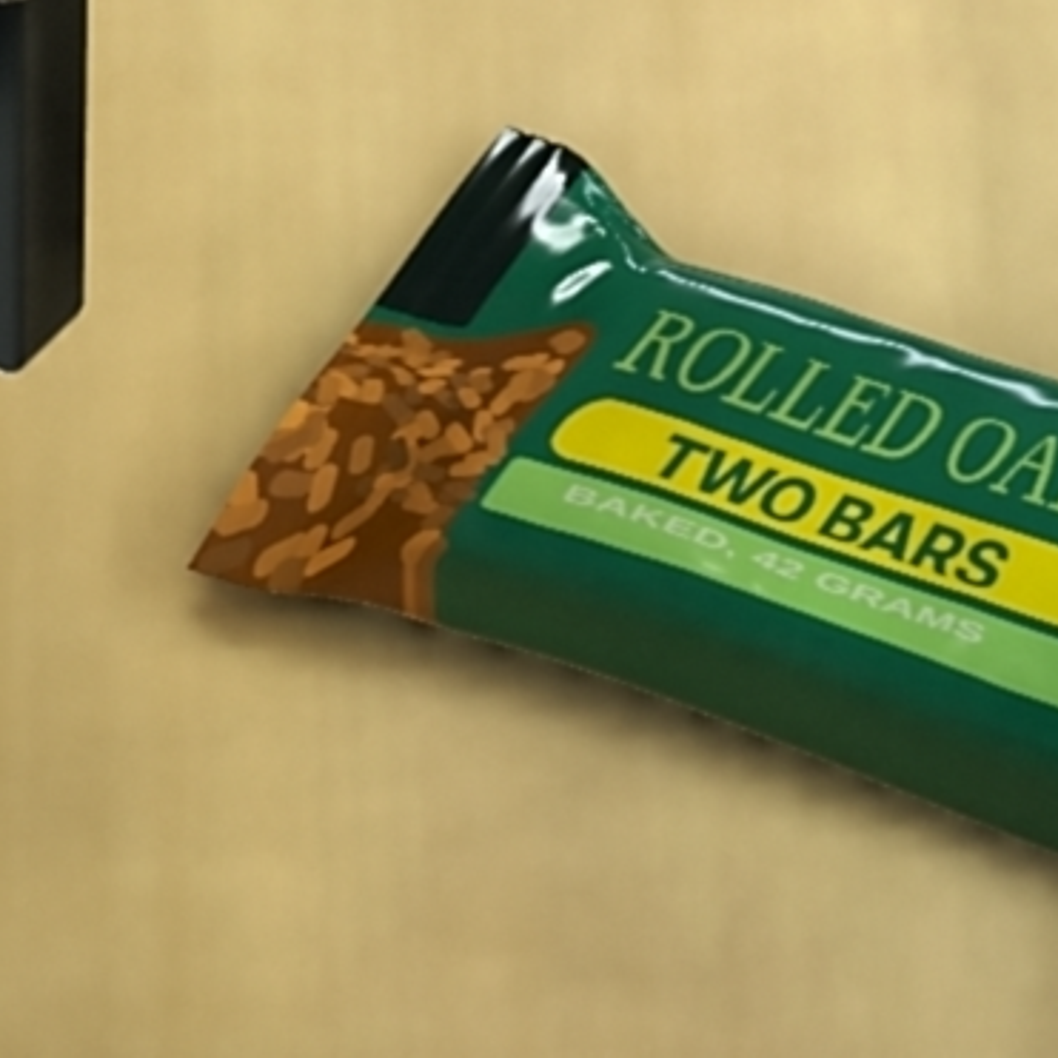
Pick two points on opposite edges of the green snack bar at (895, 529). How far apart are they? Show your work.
Actual size ≈ 4.4 cm
Edge pixels: (812, 755), (962, 350)
Size in pixels = √((962 - 812)² + (755 - 350)²) = 432 px
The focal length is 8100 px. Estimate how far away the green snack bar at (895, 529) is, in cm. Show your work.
Distance from the camera = focal length × actual size / size in pixels = 8100 × 4.4 / 432 = 82.5 cm
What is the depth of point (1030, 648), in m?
0.786
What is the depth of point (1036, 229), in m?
0.848
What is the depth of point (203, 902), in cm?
78.8
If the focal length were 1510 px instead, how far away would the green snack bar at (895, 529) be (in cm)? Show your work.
Distance from the camera = focal length × actual size / size in pixels = 1510 × 4.4 / 432 = 15.4 cm
